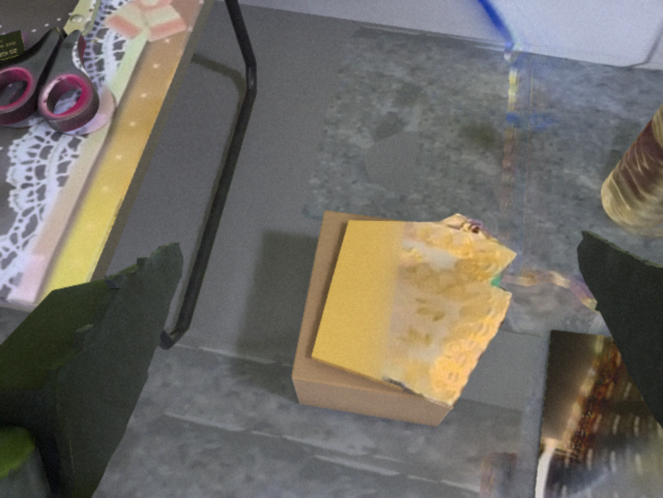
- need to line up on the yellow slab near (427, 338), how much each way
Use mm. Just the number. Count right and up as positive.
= 50, -168
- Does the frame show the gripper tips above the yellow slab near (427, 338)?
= yes
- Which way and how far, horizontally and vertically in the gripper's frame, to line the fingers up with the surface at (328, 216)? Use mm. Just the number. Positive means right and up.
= -19, -112
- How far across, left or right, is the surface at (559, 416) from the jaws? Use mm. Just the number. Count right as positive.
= 164
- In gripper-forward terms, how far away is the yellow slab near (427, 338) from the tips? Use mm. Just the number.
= 217
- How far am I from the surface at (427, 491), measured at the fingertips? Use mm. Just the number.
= 363
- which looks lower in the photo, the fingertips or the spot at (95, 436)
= the spot at (95, 436)
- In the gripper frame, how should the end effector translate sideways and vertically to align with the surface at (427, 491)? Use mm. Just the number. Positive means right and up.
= 57, -295
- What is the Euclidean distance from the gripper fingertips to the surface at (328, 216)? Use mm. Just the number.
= 321
